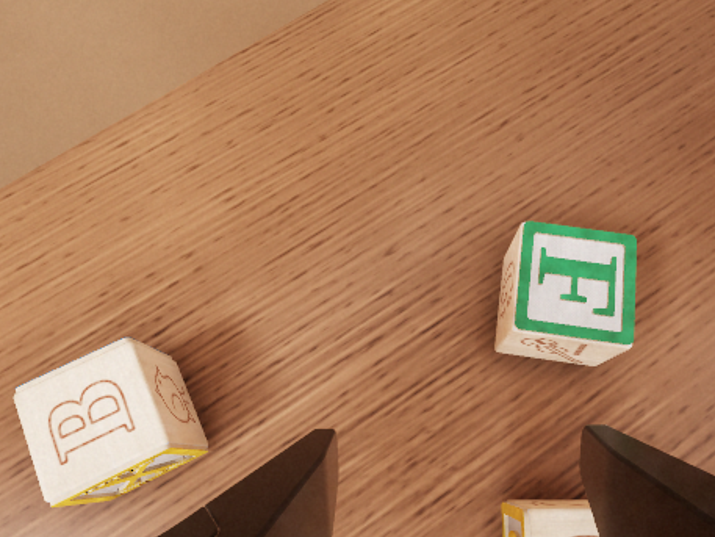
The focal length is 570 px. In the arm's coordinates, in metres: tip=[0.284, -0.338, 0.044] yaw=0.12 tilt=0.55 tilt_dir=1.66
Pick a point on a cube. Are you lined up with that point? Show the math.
Cube: at (590, 320)
Where the gripper would land: (439, 457)
Offset right in the picture ≈ 0.036 m
Offset up in the picture ≈ 0.031 m
Picture right, in the arm's axes = (cos(yaw), sin(yaw)) = (cos(0.12), sin(0.12)) = (0.993, 0.120)
Picture up, in the arm's axes = (-sin(yaw), cos(yaw)) = (-0.120, 0.993)
Move = offset right · picture right + offset up · picture up = 0.036 · (0.993, 0.120) + 0.031 · (-0.120, 0.993) = (0.032, 0.035) m
Goal = tip + move = (0.284, -0.338) + (0.032, 0.035) = (0.316, -0.303) m
Length of the move = √(0.032² + 0.035²) = 0.047 m
Lined up (within 0.02 m)? 0.047 ≥ 0.02, so no
